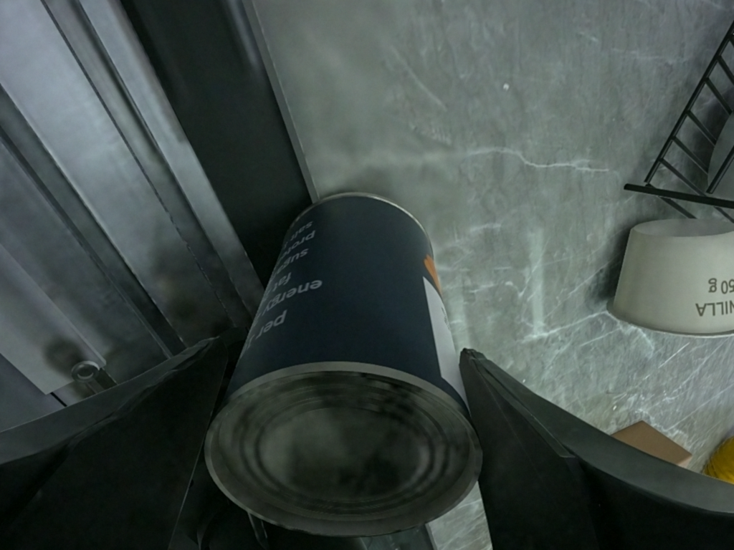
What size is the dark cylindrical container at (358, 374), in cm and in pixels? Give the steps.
Physical span ~ 11.6 cm
Opposite edges: (311, 534), (429, 237)
Span in pixels = sqrt((429 - 311)**2 + (534 - 237)**2) = 320 px
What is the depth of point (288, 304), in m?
0.121
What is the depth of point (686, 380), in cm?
56.6
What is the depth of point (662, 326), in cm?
29.4
